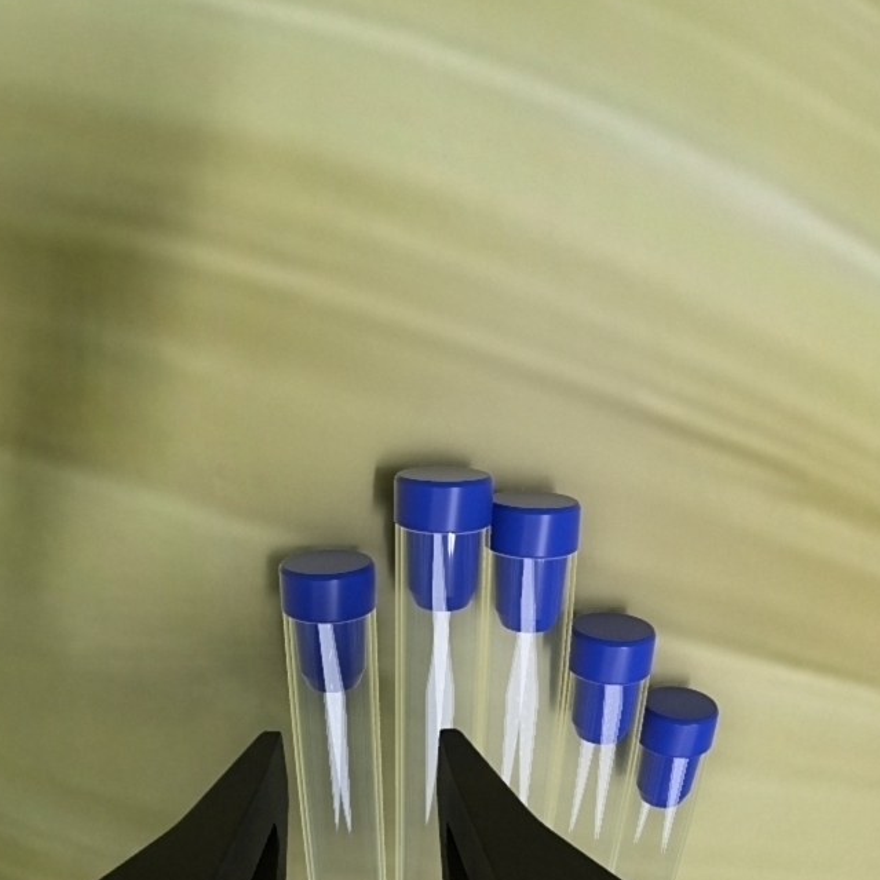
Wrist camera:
<question>How distant is the spot at pixel <393, 83> from the gripper fingertips? [m] Return JSON.</question>
<answer>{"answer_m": 0.113}</answer>
<question>Check whether the spot at pixel <153, 668> lies right of the TCP. Return JSON.</question>
<answer>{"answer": false}</answer>
<question>What's the distance to the spot at pixel <153, 668> from the camera position? [m] Return JSON.</question>
<answer>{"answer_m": 0.130}</answer>
<question>Along the gripper frame's vertical axis, how far is the spot at pixel <153, 668> from where the gripper points? [m] Return JSON. Positive means up.</question>
<answer>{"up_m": 0.001}</answer>
